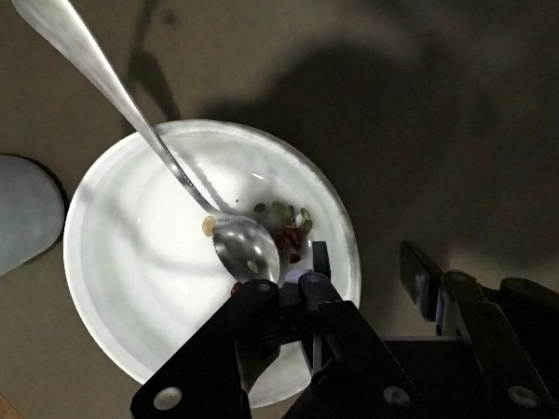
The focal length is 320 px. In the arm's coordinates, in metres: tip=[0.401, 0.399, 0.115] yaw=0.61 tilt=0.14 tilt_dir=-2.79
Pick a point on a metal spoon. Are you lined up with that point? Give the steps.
Metal spoon: pixel (228, 230)
Where the gripper would land: (356, 224)
Error right in the image: about -0.083 m
Error up in the image: about 0.000 m
Image right, in the arm's axes = (cos(yaw), sin(yaw)) = (cos(0.61), sin(0.61)) = (0.820, 0.573)
Image up, in the arm's axes = (-sin(yaw), cos(yaw)) = (-0.573, 0.820)
Move = error right * image right + error up * image up = -0.083 * (0.820, 0.573) + 0.000 * (-0.573, 0.820) = (-0.068, -0.048) m
New position = tip + move = (0.401, 0.399) + (-0.068, -0.048) = (0.333, 0.351) m
Length of the move = sqrt((-0.068)^2 + (-0.048)^2) = 0.083 m
Lined up (within 0.02 m)? 0.083 >= 0.02, so no
